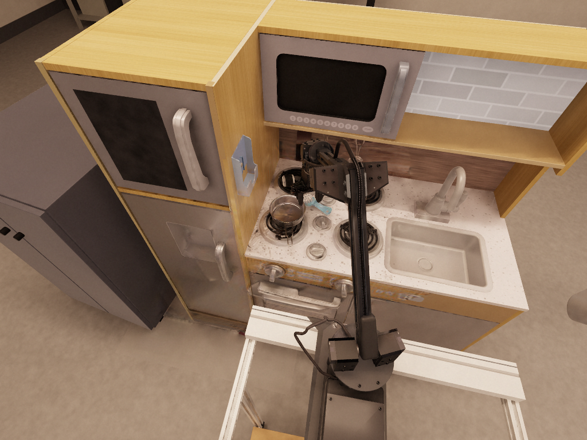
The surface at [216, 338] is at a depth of 1268 mm.
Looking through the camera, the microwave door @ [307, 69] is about 640 mm away.
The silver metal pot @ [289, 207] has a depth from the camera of 873 mm.
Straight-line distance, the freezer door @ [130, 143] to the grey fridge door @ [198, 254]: 399 mm.
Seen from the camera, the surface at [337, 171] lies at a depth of 424 mm.
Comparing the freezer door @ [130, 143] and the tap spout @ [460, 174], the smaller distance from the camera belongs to the freezer door.
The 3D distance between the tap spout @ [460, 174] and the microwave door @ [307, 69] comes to 416 mm.
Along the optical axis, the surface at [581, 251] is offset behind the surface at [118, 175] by 909 mm.
